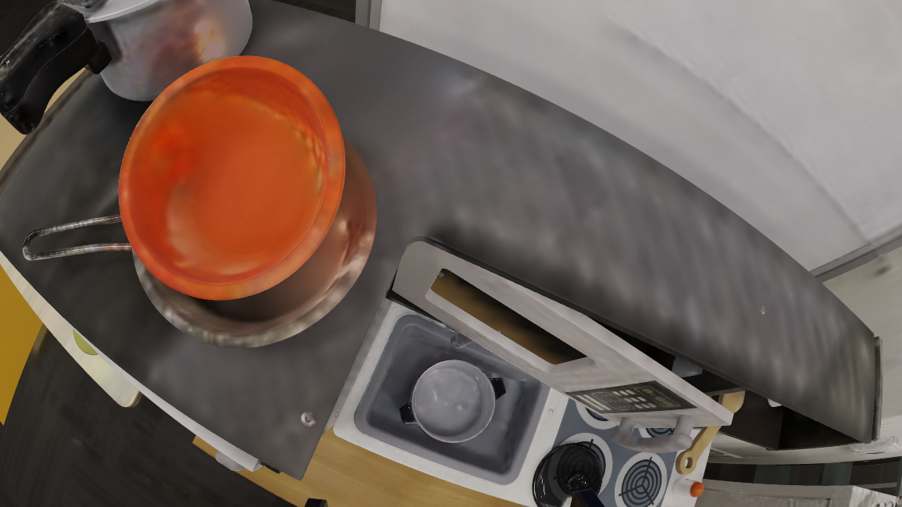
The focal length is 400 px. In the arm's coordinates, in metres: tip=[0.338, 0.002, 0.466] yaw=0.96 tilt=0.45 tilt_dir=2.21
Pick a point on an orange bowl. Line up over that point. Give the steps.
Orange bowl: at (254, 214)
Going straight down, the gripper lands at: (383, 426)
Gap right in the image ≈ -0.096 m
Gap up in the image ≈ 0.132 m
Image right, in the arm's axes = (cos(yaw), sin(yaw)) = (cos(0.96), sin(0.96)) = (0.574, 0.819)
Image up, in the arm's axes = (-sin(yaw), cos(yaw)) = (-0.819, 0.574)
Move = gap right * image right + gap up * image up = -0.096 * (0.574, 0.819) + 0.132 * (-0.819, 0.574) = (-0.163, -0.003) m
Target = tip + move = (0.338, 0.002) + (-0.163, -0.003) = (0.175, -0.001) m
Distance to move = sqrt((-0.163)^2 + (-0.003)^2) = 0.163 m
Lined up before the move (within 0.02 m)? 0.163 >= 0.02, so no
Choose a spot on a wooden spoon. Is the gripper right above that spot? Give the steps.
Wooden spoon: at (692, 455)
Going straight down, the gripper lands at: (383, 426)
Gap right in the image ≈ 0.320 m
Gap up in the image ≈ -0.051 m
Image right, in the arm's axes = (cos(yaw), sin(yaw)) = (cos(0.96), sin(0.96)) = (0.574, 0.819)
Image up, in the arm's axes = (-sin(yaw), cos(yaw)) = (-0.819, 0.574)
Move = gap right * image right + gap up * image up = 0.320 * (0.574, 0.819) + (-0.051) * (-0.819, 0.574) = (0.225, 0.233) m
Target = tip + move = (0.338, 0.002) + (0.225, 0.233) = (0.563, 0.235) m
Distance to move = sqrt(0.225^2 + 0.233^2) = 0.324 m
Lined up (within 0.02 m)? 0.324 >= 0.02, so no
